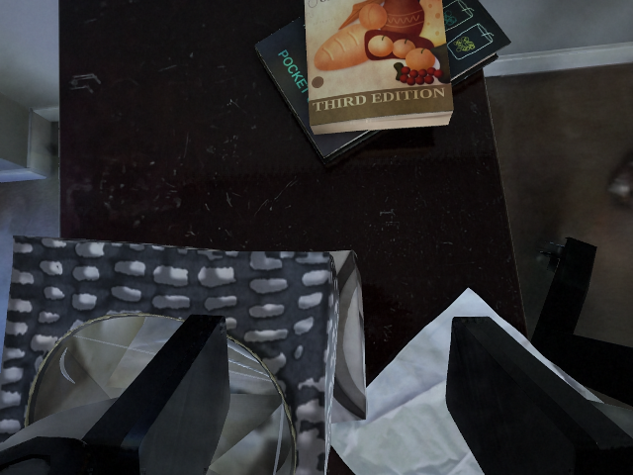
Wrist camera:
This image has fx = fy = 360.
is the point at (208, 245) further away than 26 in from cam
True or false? false
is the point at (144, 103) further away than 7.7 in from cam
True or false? true
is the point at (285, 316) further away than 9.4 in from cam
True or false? false
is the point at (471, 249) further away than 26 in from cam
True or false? false
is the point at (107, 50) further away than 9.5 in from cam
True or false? true
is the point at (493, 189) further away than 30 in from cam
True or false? false
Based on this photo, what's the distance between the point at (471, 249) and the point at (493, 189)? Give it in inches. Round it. My estimate is 3 in.
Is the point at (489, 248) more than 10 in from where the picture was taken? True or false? true
